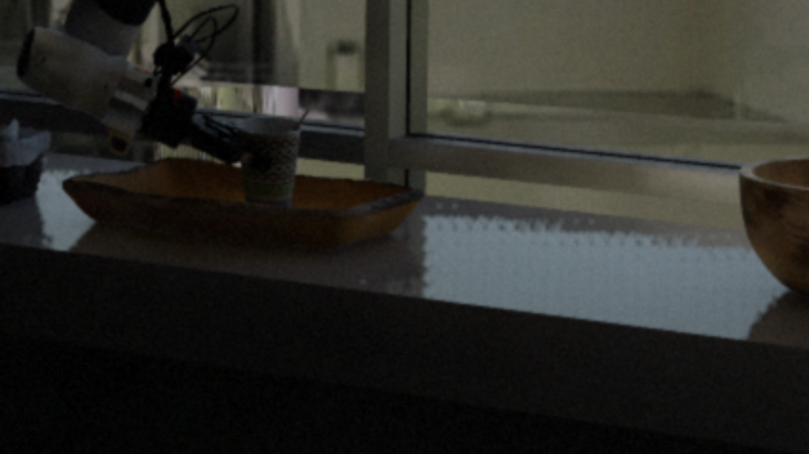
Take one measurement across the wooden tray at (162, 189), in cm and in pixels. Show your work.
Physical span ≈ 46.4 cm
Edges: (62, 183), (408, 218)
Span in the image = sqrt((408 - 62)^2 + (218 - 183)^2) = 348 px
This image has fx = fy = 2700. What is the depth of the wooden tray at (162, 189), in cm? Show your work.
Depth = focal length * physical span / span in the image = 2700 * 46.4 / 348 = 360.0 cm
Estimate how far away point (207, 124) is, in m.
3.54
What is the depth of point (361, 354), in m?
3.21
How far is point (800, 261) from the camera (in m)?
3.15
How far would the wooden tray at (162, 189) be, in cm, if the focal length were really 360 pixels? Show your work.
Depth = focal length * physical span / span in the image = 360 * 46.4 / 348 = 48.0 cm
